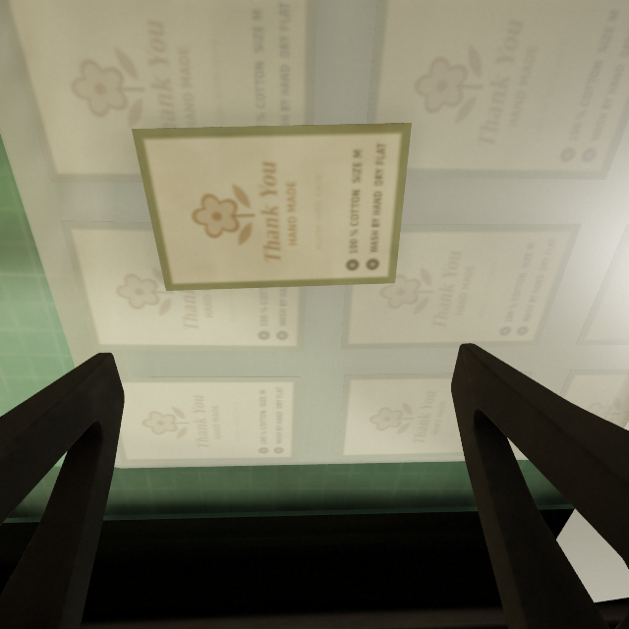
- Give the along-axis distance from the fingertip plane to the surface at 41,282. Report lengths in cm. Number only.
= 4
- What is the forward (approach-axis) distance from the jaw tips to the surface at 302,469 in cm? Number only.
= 4
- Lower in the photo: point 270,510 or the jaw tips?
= point 270,510
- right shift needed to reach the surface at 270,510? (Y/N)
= N
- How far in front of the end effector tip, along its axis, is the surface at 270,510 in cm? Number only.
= 4
